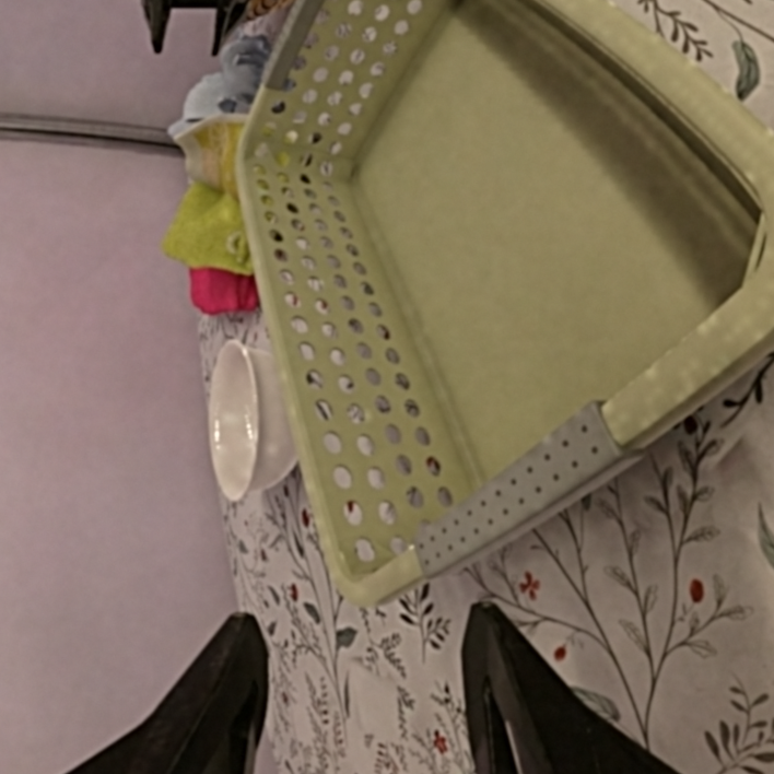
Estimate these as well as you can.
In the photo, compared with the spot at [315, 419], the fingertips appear lower.
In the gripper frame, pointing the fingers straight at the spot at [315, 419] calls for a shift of 1.8 cm to the left and 3.1 cm down.
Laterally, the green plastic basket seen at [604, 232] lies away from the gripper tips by 9.4 cm to the right.
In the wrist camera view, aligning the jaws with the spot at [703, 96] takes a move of 6.6 cm to the right and 9.8 cm up.
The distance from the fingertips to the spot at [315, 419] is 14.2 cm.
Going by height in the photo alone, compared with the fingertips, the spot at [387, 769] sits lower.
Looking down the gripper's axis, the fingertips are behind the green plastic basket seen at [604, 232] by 12.7 cm.
